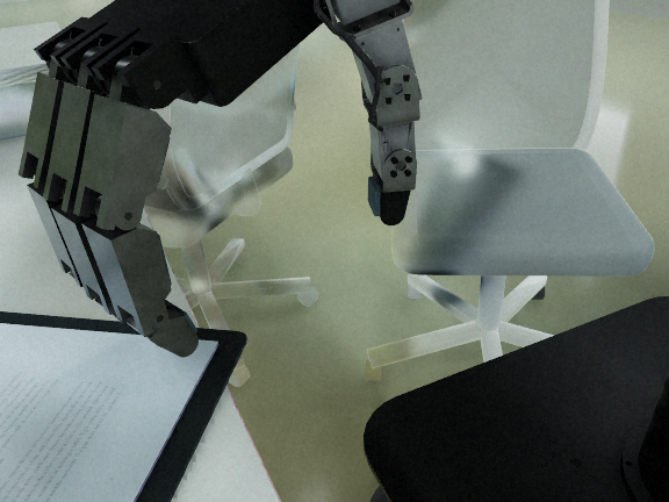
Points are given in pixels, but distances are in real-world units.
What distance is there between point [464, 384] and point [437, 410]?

6 centimeters.

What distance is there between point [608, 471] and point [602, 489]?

3 centimeters.

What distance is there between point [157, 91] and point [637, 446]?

68 centimeters.

